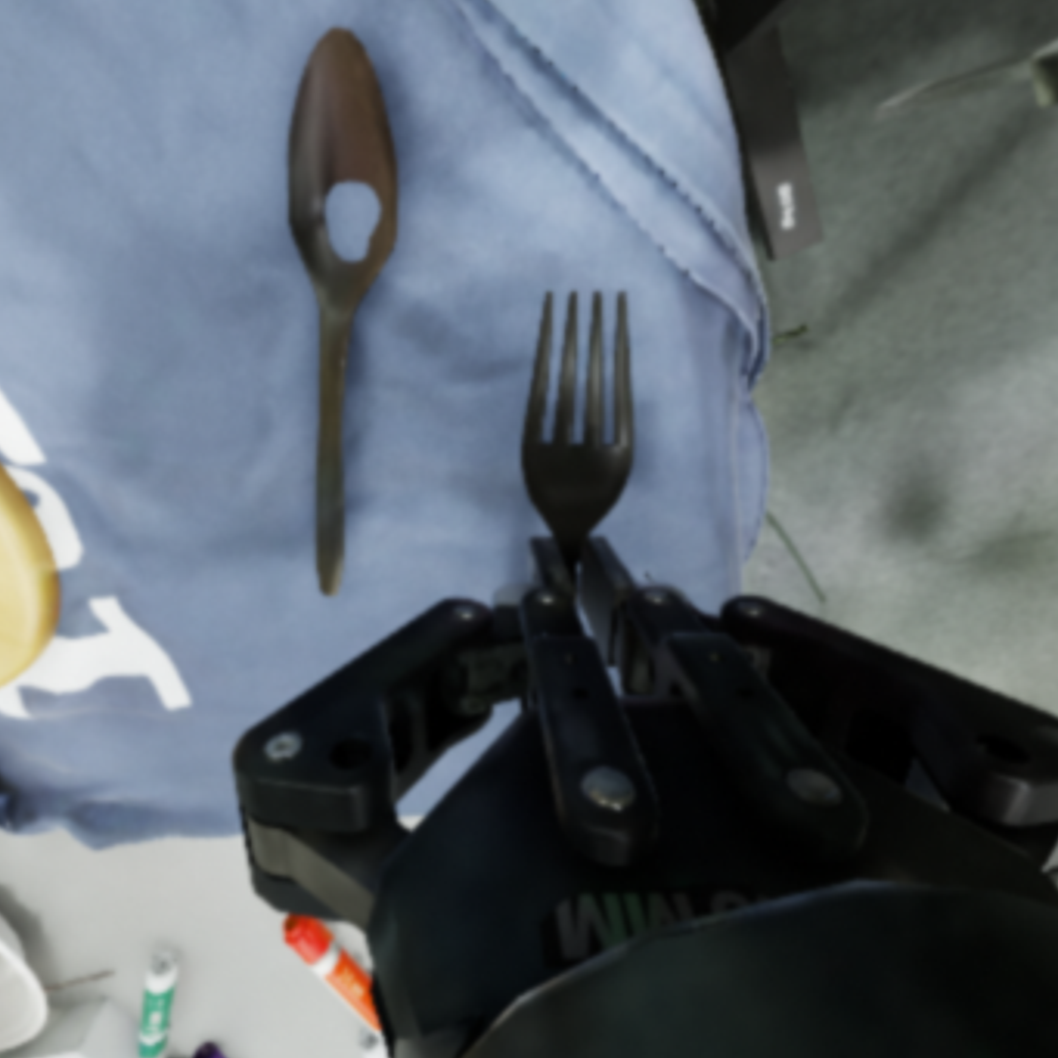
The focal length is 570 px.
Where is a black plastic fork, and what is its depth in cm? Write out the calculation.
Pixel: (584, 473)
Edges: (521, 448), (632, 448)
Apparent size = 632 - 521 = 111 px
Actual size ≈ 2.8 cm
Depth = focal length · actual size / apparent size = 570 · 2.8 / 111 = 14.4 cm
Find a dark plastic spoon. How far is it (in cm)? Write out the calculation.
Pixel: (342, 134)
Edges: (342, 27), (342, 570)
Apparent size = 570 - 27 = 543 px
Actual size ≈ 16.6 cm
Depth = focal length · actual size / apparent size = 570 · 16.6 / 543 = 17.4 cm
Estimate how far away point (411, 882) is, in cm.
6.6
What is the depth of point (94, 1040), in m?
0.397
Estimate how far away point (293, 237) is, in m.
0.174
